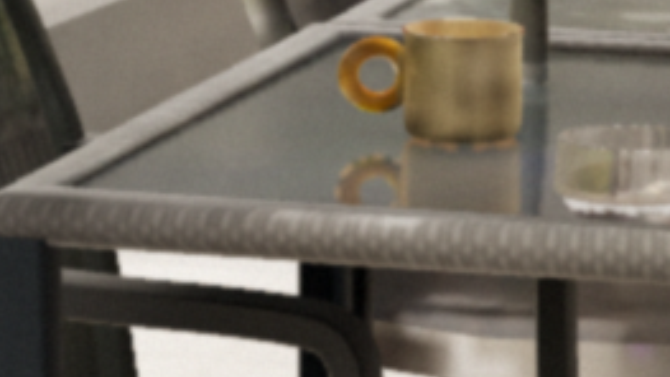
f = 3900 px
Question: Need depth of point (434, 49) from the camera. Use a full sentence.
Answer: In this image, the depth of point (434, 49) is roughly 2.95 m.

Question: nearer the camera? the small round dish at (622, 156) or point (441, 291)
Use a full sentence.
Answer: Of the small round dish at (622, 156) and point (441, 291), nearest the camera position is the small round dish at (622, 156).

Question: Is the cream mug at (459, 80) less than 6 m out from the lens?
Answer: Yes.

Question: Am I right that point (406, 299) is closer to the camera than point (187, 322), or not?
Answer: No.

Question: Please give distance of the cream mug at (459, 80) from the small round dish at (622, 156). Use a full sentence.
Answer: A straight line from the cream mug at (459, 80) to the small round dish at (622, 156) would be 0.25 m long.

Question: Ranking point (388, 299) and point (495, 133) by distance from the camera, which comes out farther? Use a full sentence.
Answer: For point (388, 299) versus point (495, 133), the deeper object is point (388, 299).

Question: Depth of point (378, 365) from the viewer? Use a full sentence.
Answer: The camera's distance to point (378, 365) comes out to 2.83 m.

